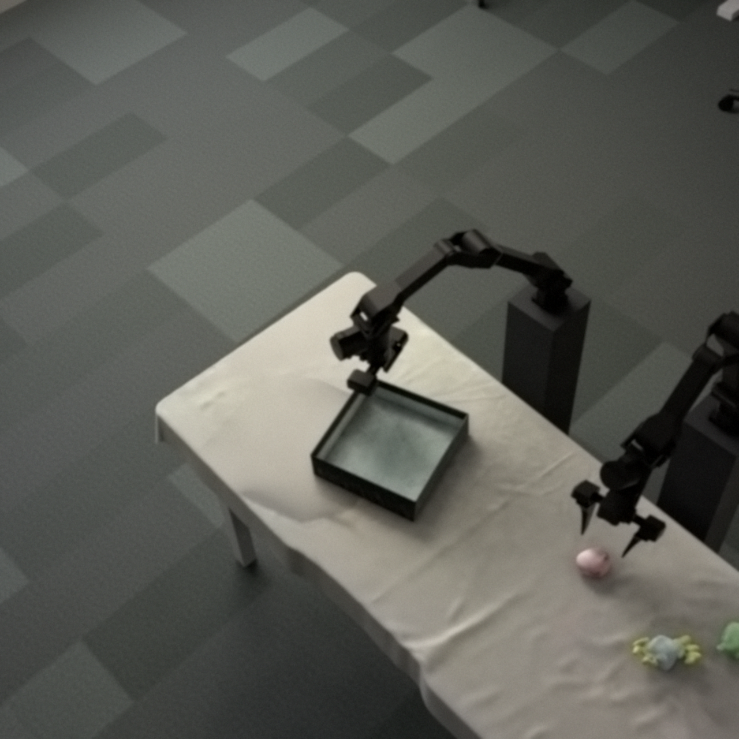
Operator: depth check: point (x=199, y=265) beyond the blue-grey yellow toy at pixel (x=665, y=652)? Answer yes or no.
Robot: yes
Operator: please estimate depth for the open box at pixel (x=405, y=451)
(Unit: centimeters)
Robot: Looking through the camera, the open box at pixel (x=405, y=451) is about 242 centimetres away.
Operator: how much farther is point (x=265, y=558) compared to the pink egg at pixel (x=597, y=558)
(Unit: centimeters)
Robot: From the camera, point (x=265, y=558) is more distant than the pink egg at pixel (x=597, y=558) by 92 centimetres.
